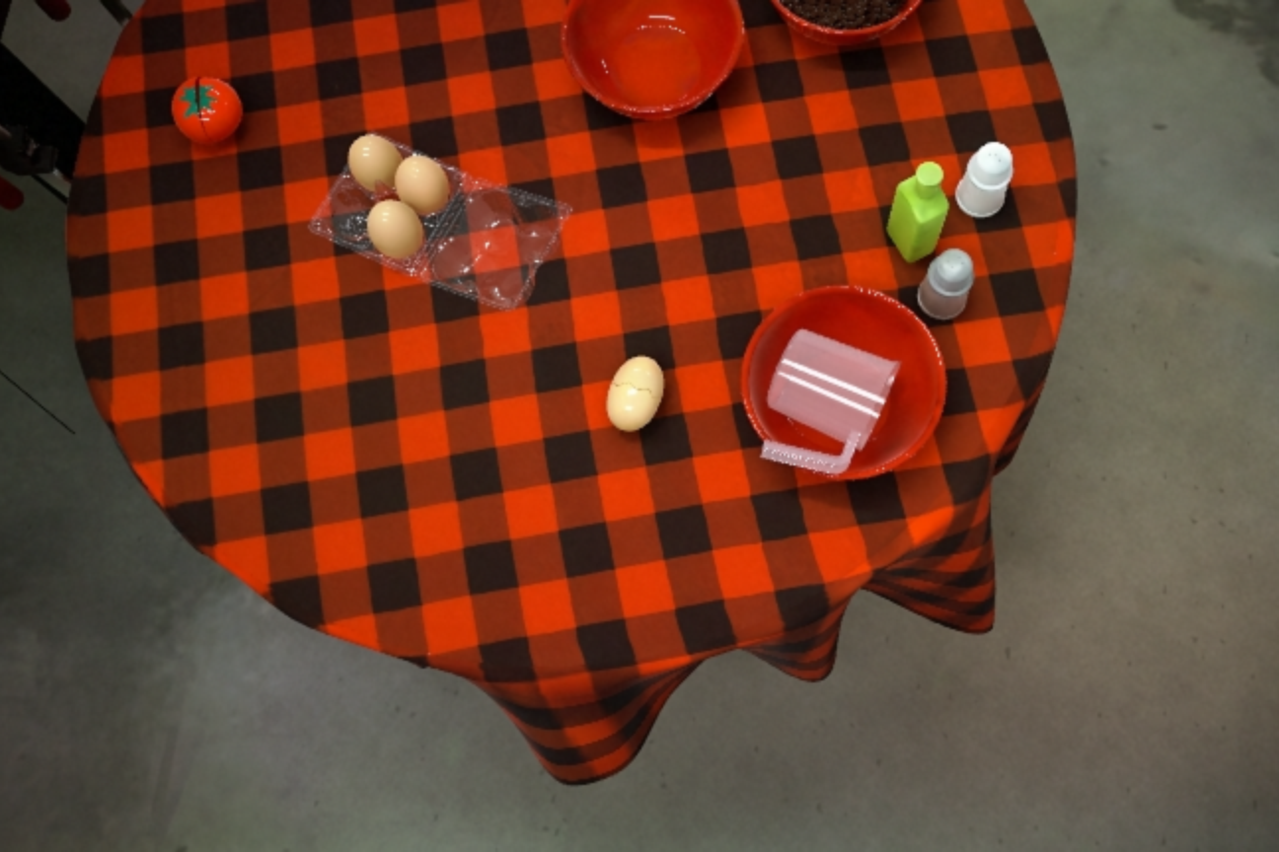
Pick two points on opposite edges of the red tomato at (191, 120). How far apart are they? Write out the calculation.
Physical size ≈ 5.1 cm
Opposite edges: (183, 83), (197, 141)
Size in pixels = √((197 − 183)² + (141 − 83)²) = 60 px
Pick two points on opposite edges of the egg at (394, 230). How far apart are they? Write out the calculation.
Physical size ≈ 5.0 cm
Opposite edges: (394, 201), (394, 258)
Size in pixels = 258 − 201 = 57 px
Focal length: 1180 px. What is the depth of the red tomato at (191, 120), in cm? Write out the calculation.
Distance from the camera = focal length × physical size / size in pixels = 1180 × 5.1 / 60 = 100.3 cm
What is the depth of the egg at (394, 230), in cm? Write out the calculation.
Distance from the camera = focal length × physical size / size in pixels = 1180 × 5.0 / 57 = 103.5 cm
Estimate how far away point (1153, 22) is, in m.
1.94
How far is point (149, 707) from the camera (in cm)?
167.6
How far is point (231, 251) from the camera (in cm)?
104.9
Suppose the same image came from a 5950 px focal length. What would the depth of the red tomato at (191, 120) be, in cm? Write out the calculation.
Distance from the camera = focal length × physical size / size in pixels = 5950 × 5.1 / 60 = 505.7 cm
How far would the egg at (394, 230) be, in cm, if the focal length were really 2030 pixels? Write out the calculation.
Distance from the camera = focal length × physical size / size in pixels = 2030 × 5.0 / 57 = 178.1 cm
